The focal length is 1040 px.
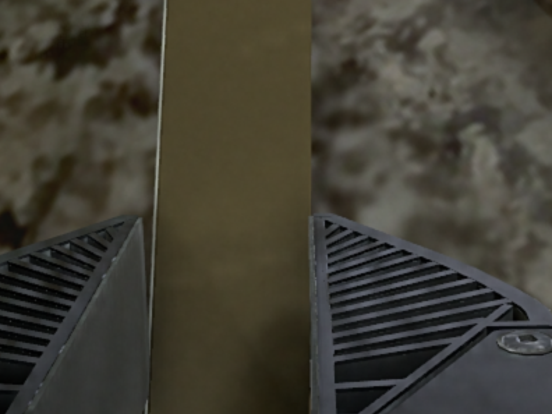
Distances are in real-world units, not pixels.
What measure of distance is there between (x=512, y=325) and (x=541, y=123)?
10.5 centimetres

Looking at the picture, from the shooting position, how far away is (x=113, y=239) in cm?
13.6

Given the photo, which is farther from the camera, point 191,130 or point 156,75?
point 156,75

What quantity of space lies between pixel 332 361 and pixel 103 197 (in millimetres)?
113

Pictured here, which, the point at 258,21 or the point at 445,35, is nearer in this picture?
the point at 258,21

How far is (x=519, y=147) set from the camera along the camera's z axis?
0.658 ft

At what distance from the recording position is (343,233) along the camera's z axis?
13.6 cm

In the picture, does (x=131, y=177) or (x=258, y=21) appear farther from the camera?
(x=131, y=177)

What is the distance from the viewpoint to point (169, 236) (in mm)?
157

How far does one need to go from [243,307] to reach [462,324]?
0.053 m

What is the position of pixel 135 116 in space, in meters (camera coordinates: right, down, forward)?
(-0.028, -0.018, 0.206)

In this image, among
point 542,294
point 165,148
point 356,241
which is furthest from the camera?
point 542,294

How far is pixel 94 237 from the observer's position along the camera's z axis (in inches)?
5.39

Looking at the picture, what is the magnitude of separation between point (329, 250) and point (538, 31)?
0.099 metres

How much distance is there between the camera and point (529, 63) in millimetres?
205

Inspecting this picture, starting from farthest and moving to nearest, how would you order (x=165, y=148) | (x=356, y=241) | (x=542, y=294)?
(x=542, y=294) → (x=165, y=148) → (x=356, y=241)

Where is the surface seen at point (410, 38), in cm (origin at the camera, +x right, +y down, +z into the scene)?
(2.7, -3.4, 20.8)

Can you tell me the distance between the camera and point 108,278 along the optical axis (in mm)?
122

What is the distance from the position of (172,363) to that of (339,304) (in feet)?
0.152

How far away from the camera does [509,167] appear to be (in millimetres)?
200

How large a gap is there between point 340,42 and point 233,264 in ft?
0.230

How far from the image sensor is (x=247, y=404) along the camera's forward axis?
0.491 feet

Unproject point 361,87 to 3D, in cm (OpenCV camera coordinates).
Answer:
(1.7, -2.4, 20.6)
